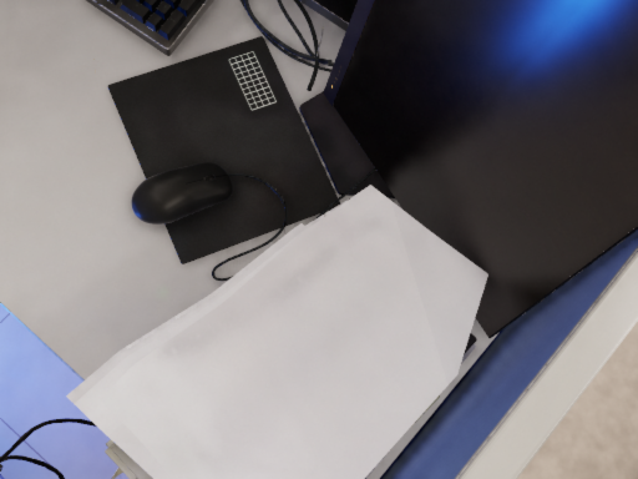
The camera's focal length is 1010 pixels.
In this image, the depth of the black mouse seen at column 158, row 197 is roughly 117 centimeters.
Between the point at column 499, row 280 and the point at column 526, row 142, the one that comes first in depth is the point at column 526, row 142.
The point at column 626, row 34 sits 73 centimeters from the camera.
